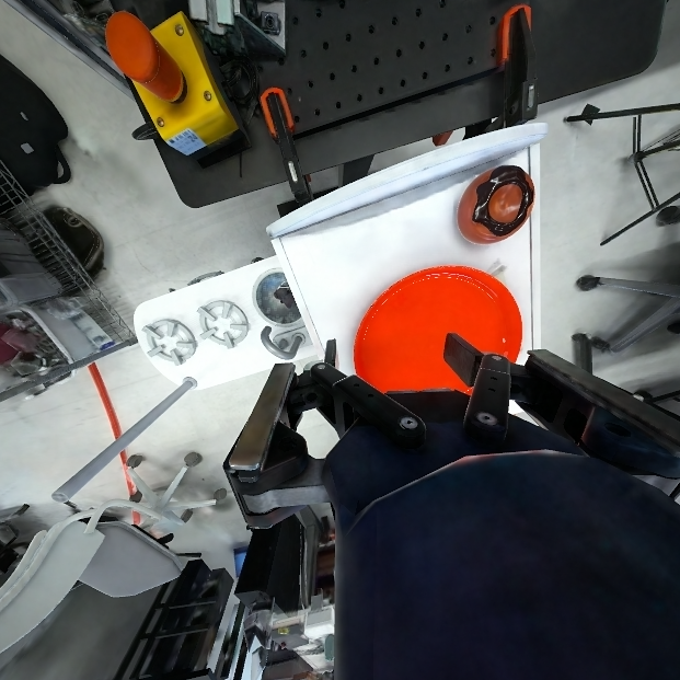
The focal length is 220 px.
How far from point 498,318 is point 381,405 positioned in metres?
0.233

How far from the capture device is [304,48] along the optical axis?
234 millimetres

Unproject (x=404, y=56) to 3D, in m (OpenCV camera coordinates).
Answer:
(0.073, -0.312, 0.235)

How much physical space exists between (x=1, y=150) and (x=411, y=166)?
1.467m

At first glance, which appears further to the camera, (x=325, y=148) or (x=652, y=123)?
(x=652, y=123)

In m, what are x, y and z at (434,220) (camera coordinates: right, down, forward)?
(0.093, -0.115, 0.209)

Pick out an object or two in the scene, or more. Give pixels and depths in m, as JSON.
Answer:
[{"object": "yellow emergency stop box", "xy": [183, 108], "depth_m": 0.217}, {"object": "office chair", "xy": [105, 567], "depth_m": 1.084}, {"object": "toy faucet", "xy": [296, 341], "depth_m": 0.599}]

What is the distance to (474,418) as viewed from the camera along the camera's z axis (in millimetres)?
72

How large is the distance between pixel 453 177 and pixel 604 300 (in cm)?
149.7

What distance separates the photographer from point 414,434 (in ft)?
0.229

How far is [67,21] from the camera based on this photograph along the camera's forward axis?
0.671 ft

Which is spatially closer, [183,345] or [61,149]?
[183,345]

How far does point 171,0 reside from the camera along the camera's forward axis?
0.230m

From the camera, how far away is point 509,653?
23mm

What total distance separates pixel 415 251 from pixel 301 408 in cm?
18.9

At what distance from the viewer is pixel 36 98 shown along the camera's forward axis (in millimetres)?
749

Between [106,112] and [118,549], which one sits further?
[118,549]

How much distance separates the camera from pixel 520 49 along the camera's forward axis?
0.217m
